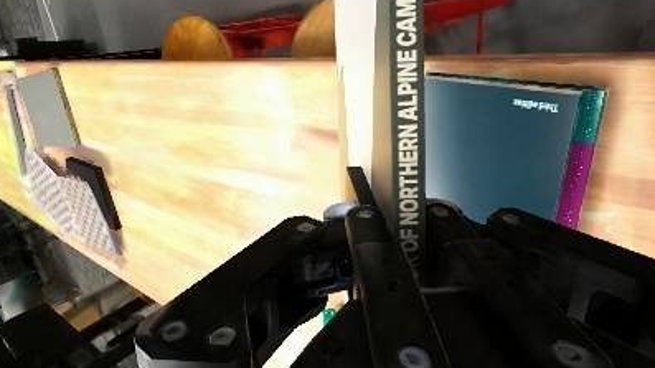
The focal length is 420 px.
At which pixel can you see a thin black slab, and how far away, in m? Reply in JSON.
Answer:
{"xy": [86, 169], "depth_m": 1.006}

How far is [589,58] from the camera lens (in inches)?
14.31

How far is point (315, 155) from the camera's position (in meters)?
0.575

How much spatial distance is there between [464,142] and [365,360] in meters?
0.354

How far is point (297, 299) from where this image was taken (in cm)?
12.7

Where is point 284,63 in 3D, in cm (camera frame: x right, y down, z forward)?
(-6.1, -16.5, 55.2)

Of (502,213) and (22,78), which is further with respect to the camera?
(22,78)

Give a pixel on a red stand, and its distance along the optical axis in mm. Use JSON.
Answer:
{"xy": [474, 5], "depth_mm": 1009}

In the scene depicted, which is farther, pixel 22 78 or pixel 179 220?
pixel 22 78

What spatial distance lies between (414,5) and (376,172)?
52 mm

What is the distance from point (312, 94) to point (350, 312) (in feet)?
1.559

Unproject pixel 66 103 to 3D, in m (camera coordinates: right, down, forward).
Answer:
(-0.668, -0.206, 0.993)

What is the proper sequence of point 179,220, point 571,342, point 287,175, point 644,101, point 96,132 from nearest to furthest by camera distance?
point 571,342 < point 644,101 < point 287,175 < point 179,220 < point 96,132

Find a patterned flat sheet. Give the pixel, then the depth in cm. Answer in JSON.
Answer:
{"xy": [93, 226], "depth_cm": 108.9}

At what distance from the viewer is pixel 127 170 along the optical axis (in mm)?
919

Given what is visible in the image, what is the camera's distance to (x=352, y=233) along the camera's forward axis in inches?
4.59

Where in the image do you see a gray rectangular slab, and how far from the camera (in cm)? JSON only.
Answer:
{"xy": [45, 106], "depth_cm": 105.8}

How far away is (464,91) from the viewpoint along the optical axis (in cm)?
38.8

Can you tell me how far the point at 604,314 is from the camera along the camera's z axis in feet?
0.389

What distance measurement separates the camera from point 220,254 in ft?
2.619

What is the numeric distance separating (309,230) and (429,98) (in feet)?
1.064
